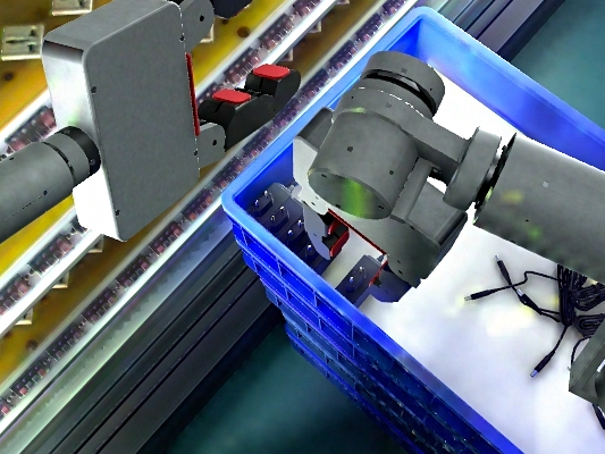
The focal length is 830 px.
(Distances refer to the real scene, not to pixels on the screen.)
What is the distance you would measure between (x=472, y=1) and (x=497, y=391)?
2.844 ft

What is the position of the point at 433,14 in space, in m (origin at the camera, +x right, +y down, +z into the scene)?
(0.190, -0.310, 1.203)

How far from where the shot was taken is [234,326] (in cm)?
142.6

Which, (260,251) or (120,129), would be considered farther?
(260,251)

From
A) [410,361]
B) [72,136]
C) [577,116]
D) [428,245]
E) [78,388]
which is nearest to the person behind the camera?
[72,136]

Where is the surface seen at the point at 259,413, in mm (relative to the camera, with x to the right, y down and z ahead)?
(-82, 355, 1574)

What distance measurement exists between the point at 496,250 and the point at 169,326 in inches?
22.93

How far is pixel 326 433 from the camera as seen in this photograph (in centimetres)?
155.4

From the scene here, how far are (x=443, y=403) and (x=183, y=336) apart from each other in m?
0.543

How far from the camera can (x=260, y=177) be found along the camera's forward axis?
44.83 inches

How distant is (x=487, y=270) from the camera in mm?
1163

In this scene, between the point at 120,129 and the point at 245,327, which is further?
the point at 245,327

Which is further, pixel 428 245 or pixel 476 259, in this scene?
pixel 476 259

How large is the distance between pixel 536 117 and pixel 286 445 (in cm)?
76.7

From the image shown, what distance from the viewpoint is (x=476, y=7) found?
164.4cm

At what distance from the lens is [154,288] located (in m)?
1.404

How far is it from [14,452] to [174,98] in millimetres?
848

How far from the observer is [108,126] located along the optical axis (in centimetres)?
63.4

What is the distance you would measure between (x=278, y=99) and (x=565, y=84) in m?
1.138

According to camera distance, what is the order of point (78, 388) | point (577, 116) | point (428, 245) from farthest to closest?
point (78, 388), point (577, 116), point (428, 245)

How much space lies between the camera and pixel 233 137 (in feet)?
2.615

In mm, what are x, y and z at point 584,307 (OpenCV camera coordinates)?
(383, 109, 1118)

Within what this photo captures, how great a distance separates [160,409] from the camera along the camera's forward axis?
137.9cm
